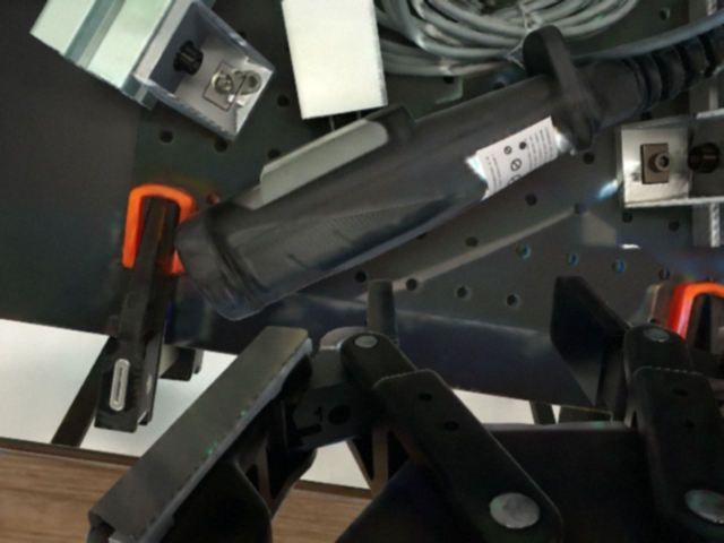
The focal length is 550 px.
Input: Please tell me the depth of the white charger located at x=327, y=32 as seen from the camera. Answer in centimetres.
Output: 23
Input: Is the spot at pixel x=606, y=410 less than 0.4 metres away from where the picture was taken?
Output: Yes.
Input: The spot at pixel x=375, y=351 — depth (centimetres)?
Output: 12
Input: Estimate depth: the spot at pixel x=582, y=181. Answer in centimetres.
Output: 27
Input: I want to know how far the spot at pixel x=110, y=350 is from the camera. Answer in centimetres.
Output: 23
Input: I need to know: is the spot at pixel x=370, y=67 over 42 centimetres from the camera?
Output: No.
